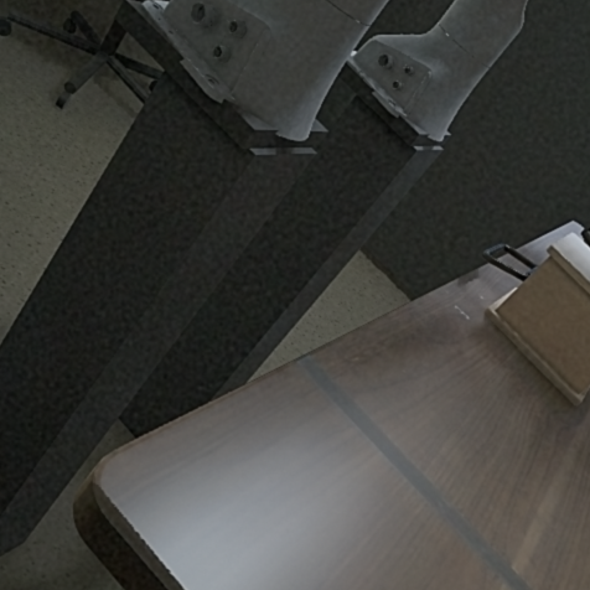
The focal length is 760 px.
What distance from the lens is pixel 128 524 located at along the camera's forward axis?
1.195 feet

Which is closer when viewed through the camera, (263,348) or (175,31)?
(175,31)

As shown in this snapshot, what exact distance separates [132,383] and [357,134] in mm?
550

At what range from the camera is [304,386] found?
1.766ft

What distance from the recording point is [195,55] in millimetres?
820

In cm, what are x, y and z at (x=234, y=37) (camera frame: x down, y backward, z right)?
(-26.1, -79.4, -6.0)

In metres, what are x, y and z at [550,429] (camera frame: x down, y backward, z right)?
(0.136, -0.743, 0.258)

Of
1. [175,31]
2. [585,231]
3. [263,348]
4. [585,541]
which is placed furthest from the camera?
[263,348]

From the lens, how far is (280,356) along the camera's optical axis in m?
2.210

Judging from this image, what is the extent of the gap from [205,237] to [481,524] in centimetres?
46.7

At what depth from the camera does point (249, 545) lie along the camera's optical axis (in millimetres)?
398

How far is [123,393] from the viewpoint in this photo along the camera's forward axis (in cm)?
108.7

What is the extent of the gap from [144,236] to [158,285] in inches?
2.30

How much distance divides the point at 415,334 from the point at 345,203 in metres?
0.626

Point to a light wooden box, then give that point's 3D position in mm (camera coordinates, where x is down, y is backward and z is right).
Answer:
(585, 326), at (35, -817, 322)

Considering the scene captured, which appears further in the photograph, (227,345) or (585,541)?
(227,345)

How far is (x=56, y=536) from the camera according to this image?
1.363m

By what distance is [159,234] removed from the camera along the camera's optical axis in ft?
2.885
